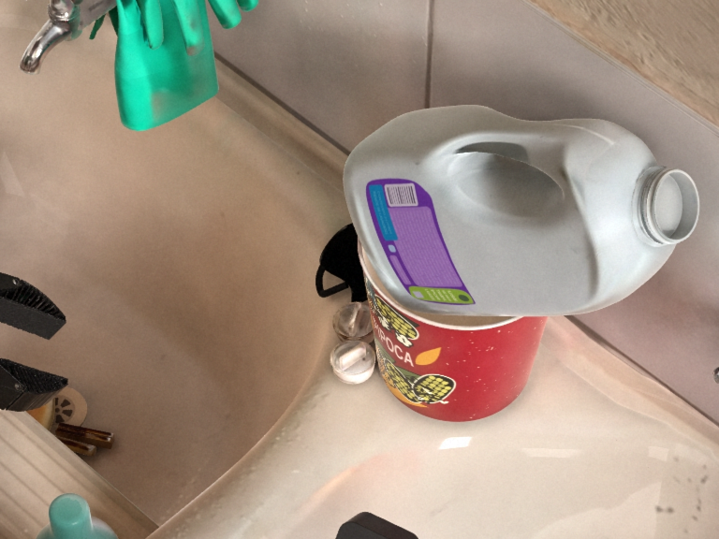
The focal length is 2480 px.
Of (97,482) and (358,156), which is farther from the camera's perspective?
(97,482)

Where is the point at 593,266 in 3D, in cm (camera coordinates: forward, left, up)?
(173.4, -16.3, 0.2)

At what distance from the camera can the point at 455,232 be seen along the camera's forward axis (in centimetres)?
181.6

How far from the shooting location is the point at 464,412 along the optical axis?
1.987 metres

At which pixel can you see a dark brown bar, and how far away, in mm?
(77,443), 2282 mm

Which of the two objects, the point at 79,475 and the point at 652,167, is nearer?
the point at 652,167

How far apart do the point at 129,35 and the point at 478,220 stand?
0.382 metres

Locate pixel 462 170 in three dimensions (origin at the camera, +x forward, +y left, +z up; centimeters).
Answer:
(181.7, -7.5, 7.2)

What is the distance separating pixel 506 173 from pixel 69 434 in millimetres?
650

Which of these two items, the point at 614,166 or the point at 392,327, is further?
the point at 392,327

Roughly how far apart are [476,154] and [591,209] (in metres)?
0.135

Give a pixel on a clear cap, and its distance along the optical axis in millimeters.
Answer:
(348, 358), 2017 millimeters

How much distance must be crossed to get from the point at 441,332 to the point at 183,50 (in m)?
0.363

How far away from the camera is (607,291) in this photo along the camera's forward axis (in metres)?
1.750

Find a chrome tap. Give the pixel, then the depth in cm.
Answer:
(58, 29), 196.5 cm

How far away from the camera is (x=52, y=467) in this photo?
2.066 meters

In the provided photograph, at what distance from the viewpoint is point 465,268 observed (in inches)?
72.03

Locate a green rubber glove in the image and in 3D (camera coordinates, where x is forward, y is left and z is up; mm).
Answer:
[196, 42], at (2062, 136, 189)

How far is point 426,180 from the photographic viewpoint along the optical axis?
1.821m

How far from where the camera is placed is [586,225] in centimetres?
172.1

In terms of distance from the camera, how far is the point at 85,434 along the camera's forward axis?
7.499 ft

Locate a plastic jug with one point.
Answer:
[475, 242]
